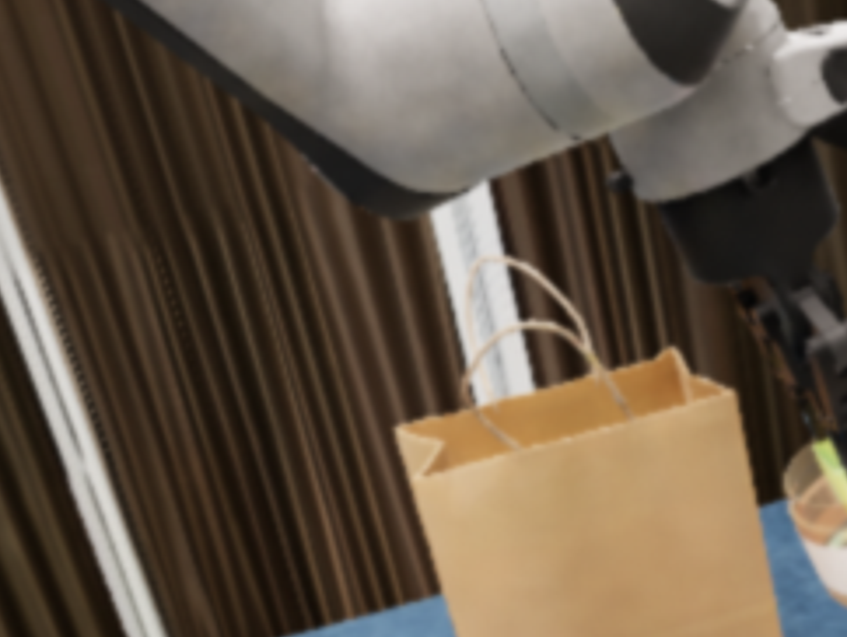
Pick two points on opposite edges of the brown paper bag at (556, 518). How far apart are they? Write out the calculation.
Physical span ≈ 20.8 cm
Edge pixels: (430, 553), (748, 465)
Span in pixels = sqrt((748 - 430)^2 + (553 - 465)^2) = 330 px
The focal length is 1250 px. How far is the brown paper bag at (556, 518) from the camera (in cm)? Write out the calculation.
Distance = focal length * physical span / span in pixels = 1250 * 20.8 / 330 = 78.8 cm
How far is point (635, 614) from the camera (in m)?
0.809
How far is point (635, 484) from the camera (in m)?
0.782
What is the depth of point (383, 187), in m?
0.487
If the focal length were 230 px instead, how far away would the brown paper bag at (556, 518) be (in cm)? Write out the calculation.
Distance = focal length * physical span / span in pixels = 230 * 20.8 / 330 = 14.5 cm
